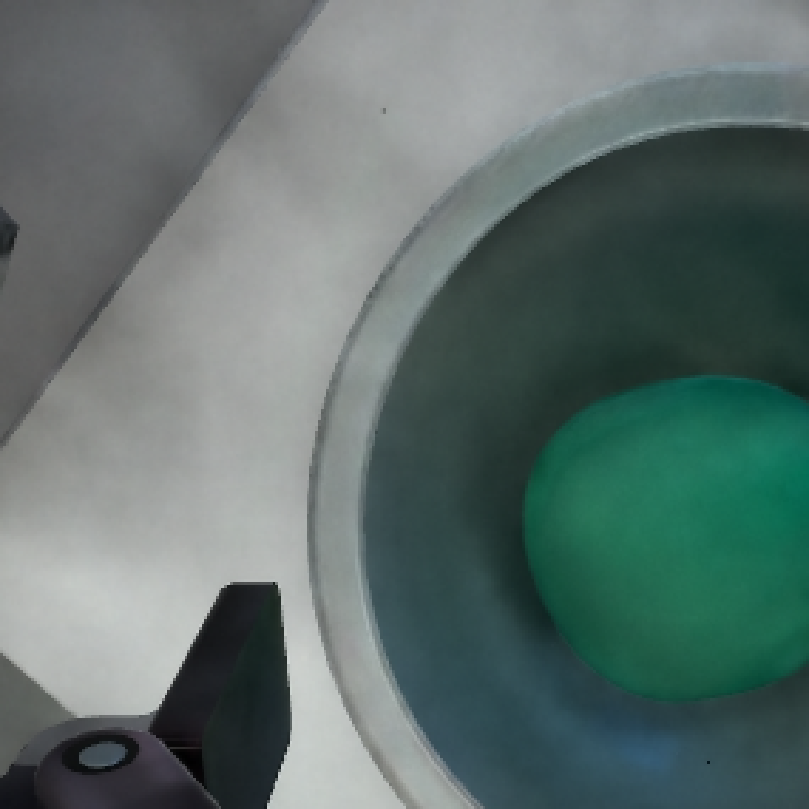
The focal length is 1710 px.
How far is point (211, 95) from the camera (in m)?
0.310
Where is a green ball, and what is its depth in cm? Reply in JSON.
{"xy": [708, 540], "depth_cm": 31.5}
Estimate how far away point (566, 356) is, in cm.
35.7
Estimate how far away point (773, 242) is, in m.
0.348
